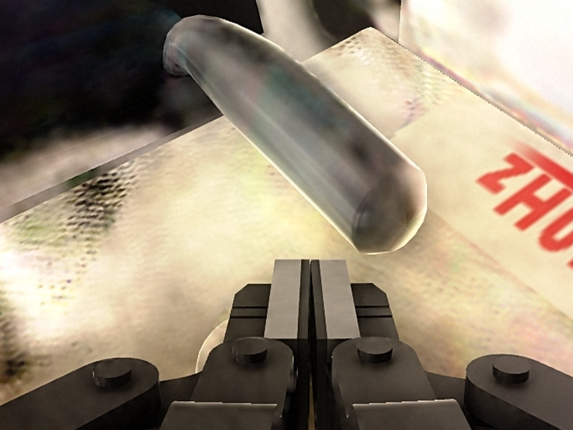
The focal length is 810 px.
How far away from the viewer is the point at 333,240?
19.0cm

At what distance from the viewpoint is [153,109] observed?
21.4 cm

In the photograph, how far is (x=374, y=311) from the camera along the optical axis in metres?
0.139

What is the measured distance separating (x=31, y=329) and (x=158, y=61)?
0.281 ft

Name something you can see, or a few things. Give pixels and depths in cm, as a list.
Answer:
- grey lever (360,156): 15.8 cm

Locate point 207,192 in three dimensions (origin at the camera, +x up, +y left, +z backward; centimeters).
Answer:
(0.6, 2.0, -20.2)

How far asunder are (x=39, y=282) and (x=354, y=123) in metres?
0.081

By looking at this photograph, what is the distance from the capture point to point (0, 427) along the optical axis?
0.321ft

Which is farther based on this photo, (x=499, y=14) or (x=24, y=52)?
(x=24, y=52)

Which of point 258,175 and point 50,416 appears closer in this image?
point 50,416

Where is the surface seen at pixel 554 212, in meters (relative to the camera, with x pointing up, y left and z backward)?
(0.001, -0.065, -0.193)

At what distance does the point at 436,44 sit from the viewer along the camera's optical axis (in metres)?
0.239

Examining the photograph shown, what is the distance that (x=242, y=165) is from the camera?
208 millimetres

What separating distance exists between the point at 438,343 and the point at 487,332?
0.036 ft

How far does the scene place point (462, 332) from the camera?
171 millimetres

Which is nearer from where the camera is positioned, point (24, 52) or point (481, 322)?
point (481, 322)

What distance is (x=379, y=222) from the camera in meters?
0.157

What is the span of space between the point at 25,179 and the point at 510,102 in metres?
0.131
